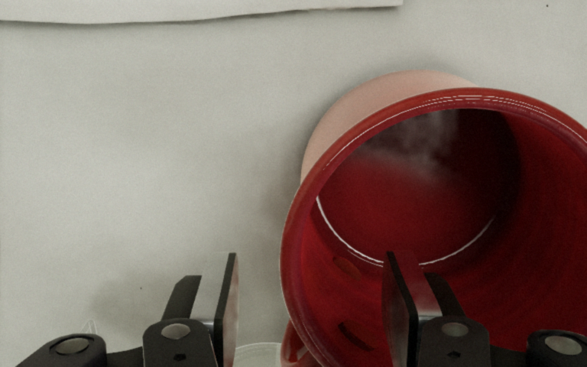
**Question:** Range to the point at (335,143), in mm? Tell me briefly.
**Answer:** Close to 163 millimetres.

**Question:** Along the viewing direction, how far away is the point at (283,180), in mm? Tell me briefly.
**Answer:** Maybe 249 millimetres.

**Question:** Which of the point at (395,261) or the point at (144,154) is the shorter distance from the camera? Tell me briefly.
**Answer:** the point at (395,261)

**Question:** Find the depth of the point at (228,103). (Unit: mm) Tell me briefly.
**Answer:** It's about 240 millimetres away.

